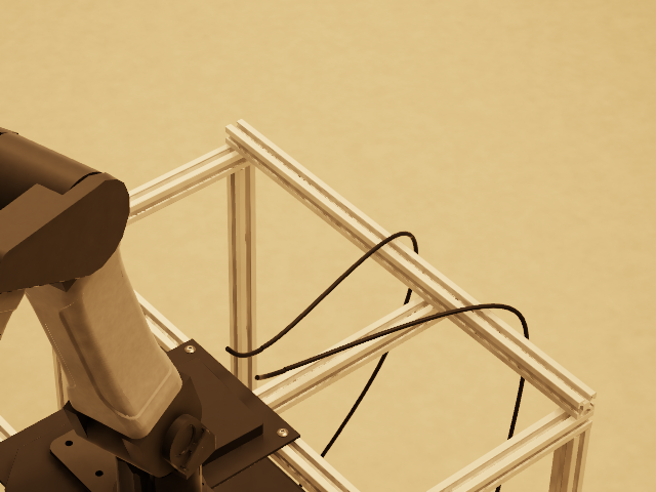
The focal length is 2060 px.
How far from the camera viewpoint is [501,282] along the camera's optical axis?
2.84 metres

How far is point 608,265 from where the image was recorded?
2.87 metres

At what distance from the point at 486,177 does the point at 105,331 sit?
1750 millimetres

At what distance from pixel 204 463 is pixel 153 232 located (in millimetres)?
1355

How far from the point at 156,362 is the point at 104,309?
3.74 inches

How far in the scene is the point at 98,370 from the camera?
1.33 meters

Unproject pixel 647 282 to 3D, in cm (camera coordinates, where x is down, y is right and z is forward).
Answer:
(5.0, 44.1, 284.1)

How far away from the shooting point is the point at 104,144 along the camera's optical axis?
3053mm

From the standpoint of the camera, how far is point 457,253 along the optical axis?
2880 mm

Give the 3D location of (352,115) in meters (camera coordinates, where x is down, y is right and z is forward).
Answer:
(-0.198, 0.037, 3.117)

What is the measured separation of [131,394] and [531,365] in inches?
16.65

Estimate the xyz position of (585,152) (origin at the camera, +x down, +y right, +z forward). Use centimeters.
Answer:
(-14.0, 38.4, 305.8)

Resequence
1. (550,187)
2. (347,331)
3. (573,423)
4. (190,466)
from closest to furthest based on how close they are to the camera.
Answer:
1. (190,466)
2. (573,423)
3. (347,331)
4. (550,187)

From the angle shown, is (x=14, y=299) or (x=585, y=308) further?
(x=585, y=308)

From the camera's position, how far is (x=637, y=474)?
8.430 ft

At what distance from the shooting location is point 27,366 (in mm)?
2695

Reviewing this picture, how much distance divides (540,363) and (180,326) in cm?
114.2

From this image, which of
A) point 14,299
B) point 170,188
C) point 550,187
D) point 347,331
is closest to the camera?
point 14,299

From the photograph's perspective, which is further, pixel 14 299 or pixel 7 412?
pixel 7 412

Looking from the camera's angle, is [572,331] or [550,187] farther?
[550,187]

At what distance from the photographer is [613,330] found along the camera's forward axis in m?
2.77

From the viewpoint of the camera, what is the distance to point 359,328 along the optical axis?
9.058ft

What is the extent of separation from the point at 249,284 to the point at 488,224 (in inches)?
37.68
